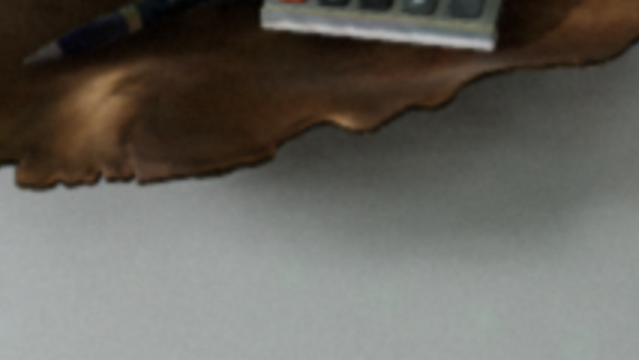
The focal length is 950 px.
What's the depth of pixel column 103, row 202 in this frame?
0.371 metres
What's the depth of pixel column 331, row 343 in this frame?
0.333 metres
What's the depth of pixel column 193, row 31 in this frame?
0.406 metres
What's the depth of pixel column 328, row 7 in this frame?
0.387 metres
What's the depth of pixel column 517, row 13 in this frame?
0.389 metres
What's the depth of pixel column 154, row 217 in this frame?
0.365 metres
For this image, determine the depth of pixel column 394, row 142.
0.380 metres
